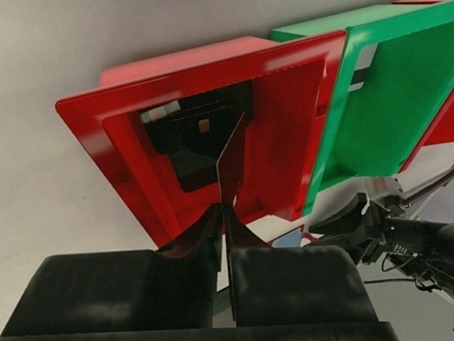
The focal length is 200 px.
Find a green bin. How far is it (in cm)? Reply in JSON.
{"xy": [416, 63], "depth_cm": 15.4}
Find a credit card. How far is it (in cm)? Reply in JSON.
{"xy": [229, 157], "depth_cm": 12.9}
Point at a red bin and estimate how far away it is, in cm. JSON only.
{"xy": [453, 117], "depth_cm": 23.4}
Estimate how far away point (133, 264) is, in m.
0.035
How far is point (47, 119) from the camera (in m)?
0.127
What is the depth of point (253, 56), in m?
0.078
